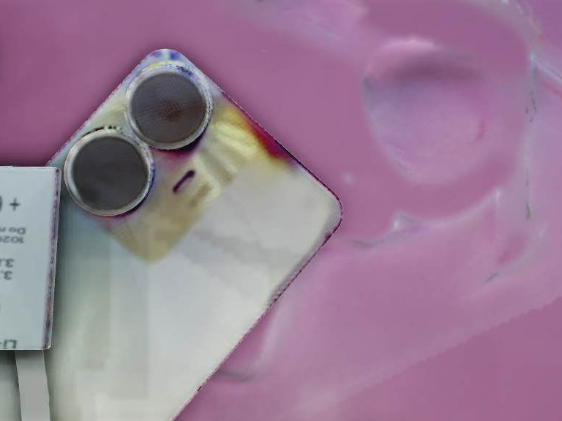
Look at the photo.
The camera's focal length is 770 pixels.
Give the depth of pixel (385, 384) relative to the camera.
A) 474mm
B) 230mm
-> B)
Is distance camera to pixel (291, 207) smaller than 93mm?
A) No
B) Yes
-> A)
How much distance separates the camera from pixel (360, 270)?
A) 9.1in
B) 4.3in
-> A)
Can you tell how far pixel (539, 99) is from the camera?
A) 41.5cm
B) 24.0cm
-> B)
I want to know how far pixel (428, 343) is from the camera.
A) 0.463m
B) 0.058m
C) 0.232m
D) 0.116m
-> C)
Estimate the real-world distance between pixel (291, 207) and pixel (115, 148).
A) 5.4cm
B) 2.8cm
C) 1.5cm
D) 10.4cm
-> A)
